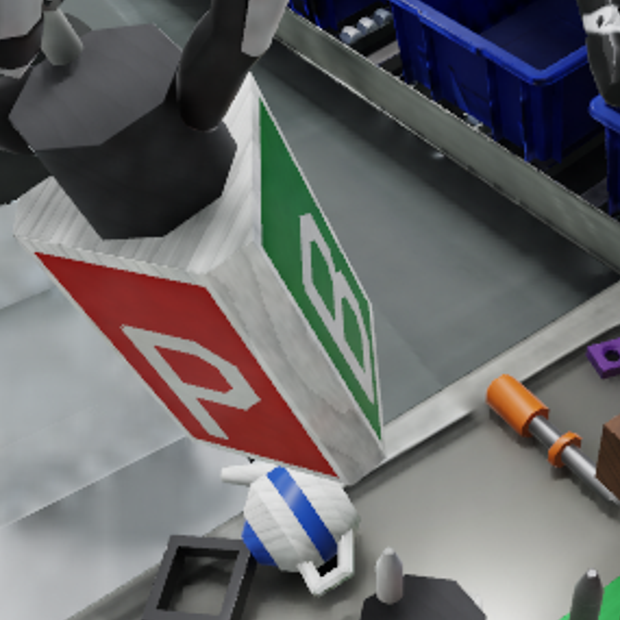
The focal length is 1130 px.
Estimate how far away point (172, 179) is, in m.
0.182
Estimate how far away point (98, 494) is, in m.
0.998
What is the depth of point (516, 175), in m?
1.606
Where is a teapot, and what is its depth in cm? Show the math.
Location: (310, 514)
Endpoints: (167, 542), (354, 561)
Apparent size = sqrt((354 - 167)^2 + (561 - 542)^2) = 188 px
Physical size ≈ 7.1 cm
Depth = focal length * physical size / apparent size = 1130 * 7.1 / 188 = 42.7 cm
